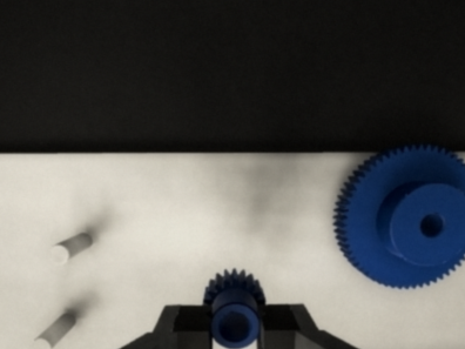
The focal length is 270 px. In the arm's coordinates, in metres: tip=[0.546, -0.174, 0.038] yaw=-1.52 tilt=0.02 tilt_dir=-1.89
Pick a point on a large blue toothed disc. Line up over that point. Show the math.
Large blue toothed disc: pixel (390, 225)
Spot straight below the gripper: (231, 277)
Error right in the picture ~ 0.061 m
Error up in the picture ~ 0.029 m
Picture right, in the arm's axes = (cos(yaw), sin(yaw)) = (cos(-1.52), sin(-1.52)) = (0.051, -0.999)
Picture up, in the arm's axes = (-sin(yaw), cos(yaw)) = (0.999, 0.051)
Move = error right * picture right + error up * picture up = 0.061 * (0.051, -0.999) + 0.029 * (0.999, 0.051) = (0.032, -0.059) m
Target = tip + move = (0.546, -0.174) + (0.032, -0.059) = (0.578, -0.233) m
Distance to move = sqrt(0.032**2 + (-0.059)**2) = 0.067 m
Already lined up (within 0.02 m)? 0.067 >= 0.02, so no
